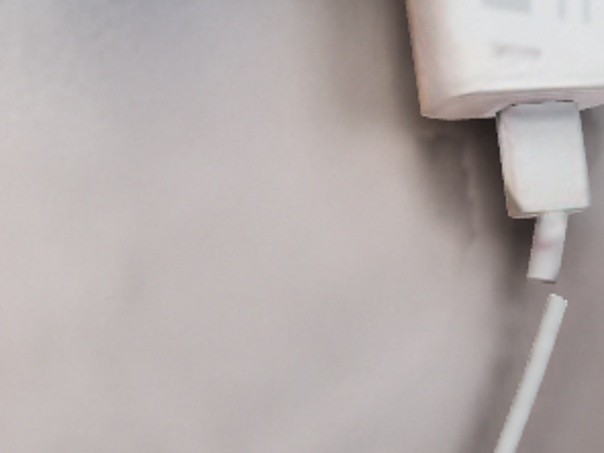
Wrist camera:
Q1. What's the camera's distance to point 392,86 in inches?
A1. 11.2 inches

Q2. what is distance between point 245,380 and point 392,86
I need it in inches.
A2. 2.5 inches

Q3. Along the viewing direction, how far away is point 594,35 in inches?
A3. 10.8 inches

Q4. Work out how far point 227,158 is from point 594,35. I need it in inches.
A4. 2.8 inches

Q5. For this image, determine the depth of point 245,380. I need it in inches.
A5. 10.5 inches

